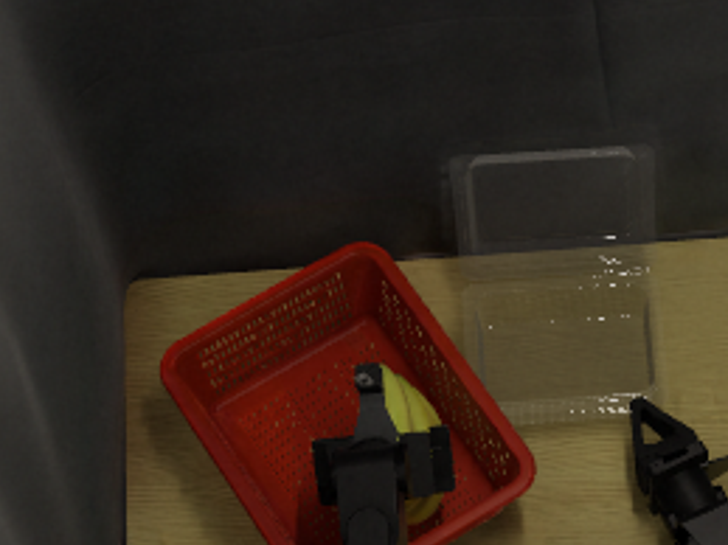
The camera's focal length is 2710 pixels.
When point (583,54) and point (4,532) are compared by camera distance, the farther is point (583,54).
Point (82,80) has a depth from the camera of 2.63 metres.
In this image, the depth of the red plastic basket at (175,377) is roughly 2.80 metres.
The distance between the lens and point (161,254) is 2.95 metres.
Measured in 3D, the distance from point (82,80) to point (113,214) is 0.23 metres.
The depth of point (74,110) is 2.65 metres.
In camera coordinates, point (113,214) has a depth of 2.83 metres.
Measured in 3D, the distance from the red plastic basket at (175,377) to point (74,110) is 0.31 metres.
